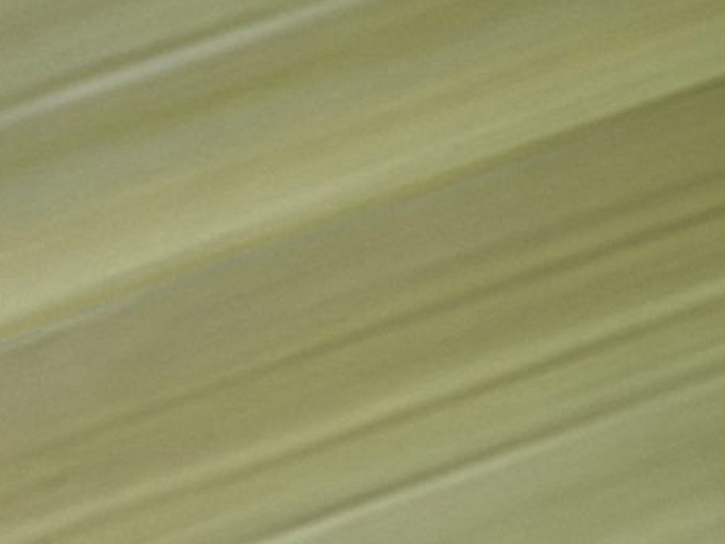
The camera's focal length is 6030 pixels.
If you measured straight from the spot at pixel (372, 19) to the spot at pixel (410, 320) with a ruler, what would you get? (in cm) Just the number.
6.3
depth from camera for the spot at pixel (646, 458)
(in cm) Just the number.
115.7
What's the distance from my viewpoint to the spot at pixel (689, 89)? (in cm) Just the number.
118.6
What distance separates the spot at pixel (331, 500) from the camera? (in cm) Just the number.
114.7
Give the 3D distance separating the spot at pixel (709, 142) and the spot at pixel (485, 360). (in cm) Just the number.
6.5
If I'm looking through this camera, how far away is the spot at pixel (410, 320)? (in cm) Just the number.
116.2
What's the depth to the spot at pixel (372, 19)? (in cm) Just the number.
118.4
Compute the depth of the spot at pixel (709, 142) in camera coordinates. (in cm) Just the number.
118.2
